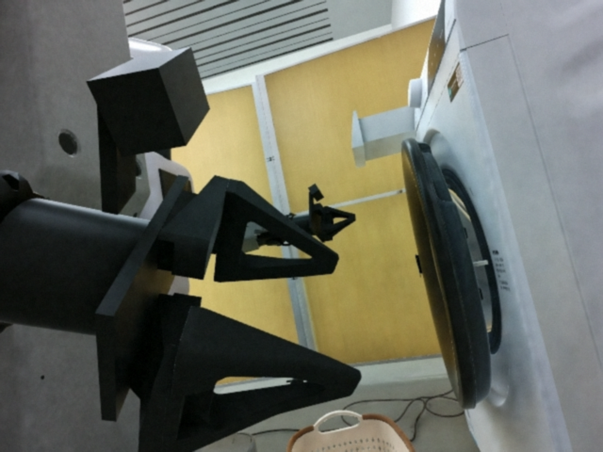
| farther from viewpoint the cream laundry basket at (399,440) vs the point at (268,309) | The point at (268,309). |
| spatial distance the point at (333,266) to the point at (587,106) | 35.1 centimeters. |
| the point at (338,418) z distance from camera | 120.5 centimeters. |
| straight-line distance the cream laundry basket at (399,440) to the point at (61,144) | 78.6 centimeters. |
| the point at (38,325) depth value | 15.4 centimeters. |
